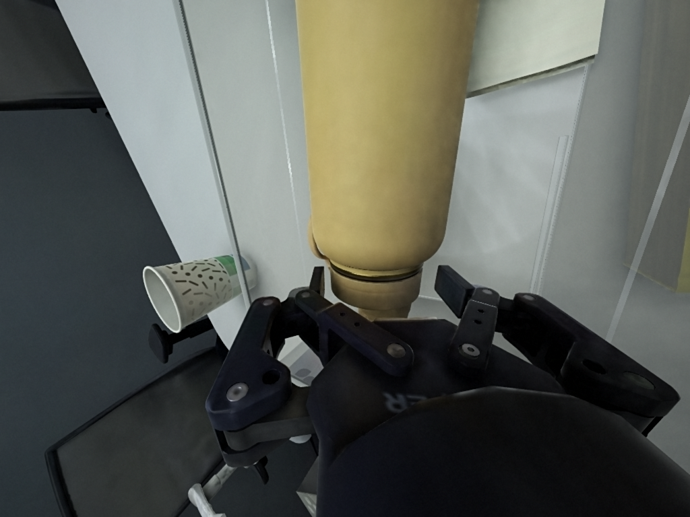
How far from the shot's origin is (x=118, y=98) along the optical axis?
40.9cm

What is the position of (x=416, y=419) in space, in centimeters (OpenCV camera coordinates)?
(1.3, 2.8, 3.7)

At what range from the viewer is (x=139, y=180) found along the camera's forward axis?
4.111 ft

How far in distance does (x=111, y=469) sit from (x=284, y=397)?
4.245 feet

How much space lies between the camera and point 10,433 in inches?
30.83

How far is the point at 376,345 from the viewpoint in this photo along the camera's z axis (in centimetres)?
7.2

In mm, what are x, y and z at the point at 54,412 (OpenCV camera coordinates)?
(-1194, 634, 863)

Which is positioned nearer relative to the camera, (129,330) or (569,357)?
(569,357)

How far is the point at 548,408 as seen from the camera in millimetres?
35

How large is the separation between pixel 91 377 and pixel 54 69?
1198 mm

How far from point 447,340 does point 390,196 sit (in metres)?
0.067

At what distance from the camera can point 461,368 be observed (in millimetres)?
68

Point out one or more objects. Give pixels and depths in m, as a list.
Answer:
- paper cup without lid [186,287]: 0.245 m
- yellow bottle [374,223]: 0.106 m

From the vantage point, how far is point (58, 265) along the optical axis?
95.7 cm

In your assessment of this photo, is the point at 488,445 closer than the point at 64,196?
Yes

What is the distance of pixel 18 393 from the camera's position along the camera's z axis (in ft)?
2.667

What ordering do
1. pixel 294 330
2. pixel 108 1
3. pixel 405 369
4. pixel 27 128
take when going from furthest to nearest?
pixel 27 128 > pixel 108 1 > pixel 294 330 > pixel 405 369

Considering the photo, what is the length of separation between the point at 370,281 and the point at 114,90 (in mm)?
643
